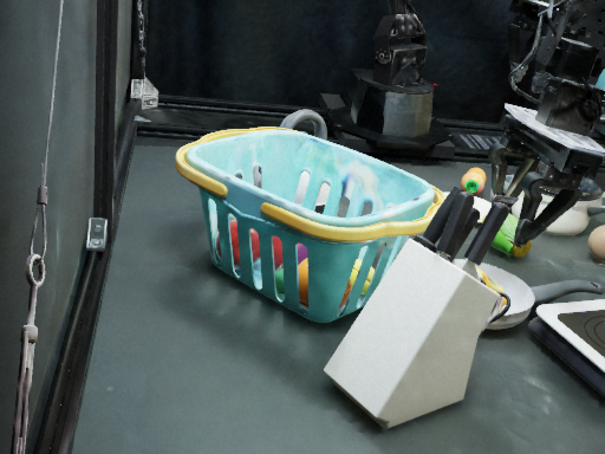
I'm wondering whether the knife block seen at (373, 364) is less wide than 4.9 centimeters.
Answer: Nope
Please tell me whether the teal basket or the black handled knife seen at (493, 224) is farther from the camera.
Answer: The teal basket
